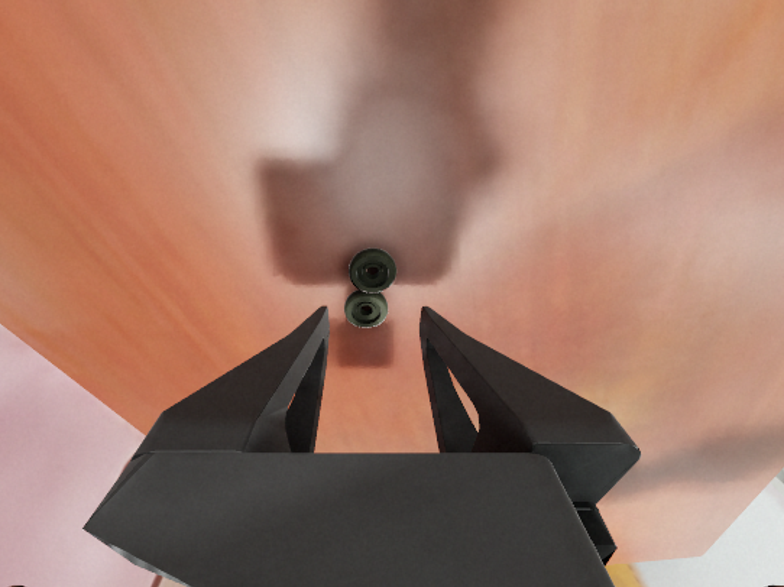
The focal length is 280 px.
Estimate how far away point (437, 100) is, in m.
0.125
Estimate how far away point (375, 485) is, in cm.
4.3
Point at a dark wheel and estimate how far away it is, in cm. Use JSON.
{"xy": [360, 282], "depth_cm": 16.6}
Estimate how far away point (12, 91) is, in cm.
12.3
